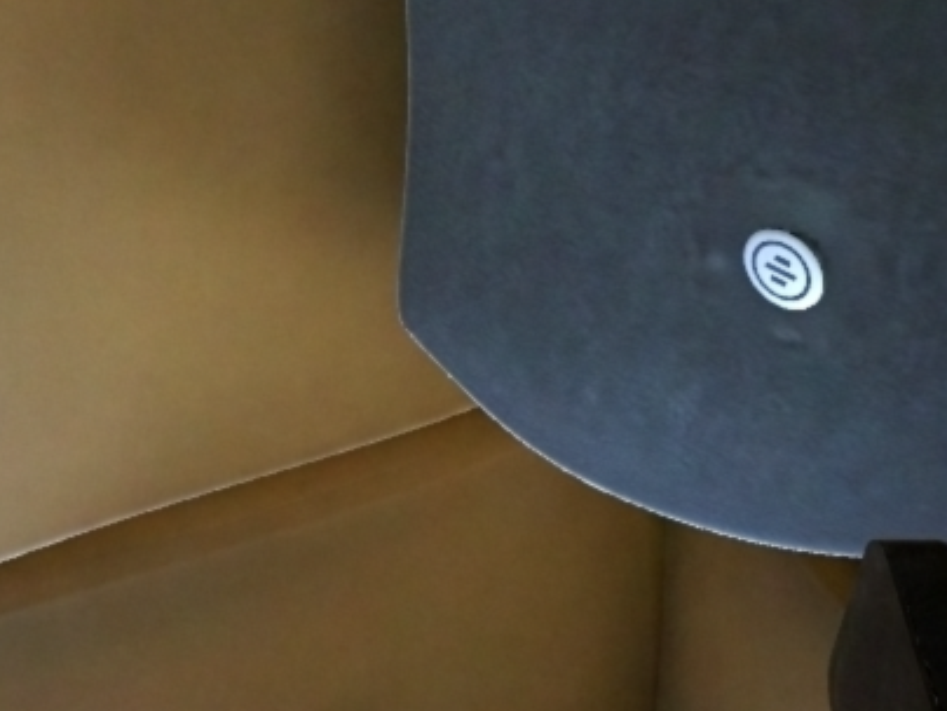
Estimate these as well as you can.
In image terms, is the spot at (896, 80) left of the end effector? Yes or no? No.
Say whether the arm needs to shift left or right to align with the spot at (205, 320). left
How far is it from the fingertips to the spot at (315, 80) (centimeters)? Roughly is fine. 34
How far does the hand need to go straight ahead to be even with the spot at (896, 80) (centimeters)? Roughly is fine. 16
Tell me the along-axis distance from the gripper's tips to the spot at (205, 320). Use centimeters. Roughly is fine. 29
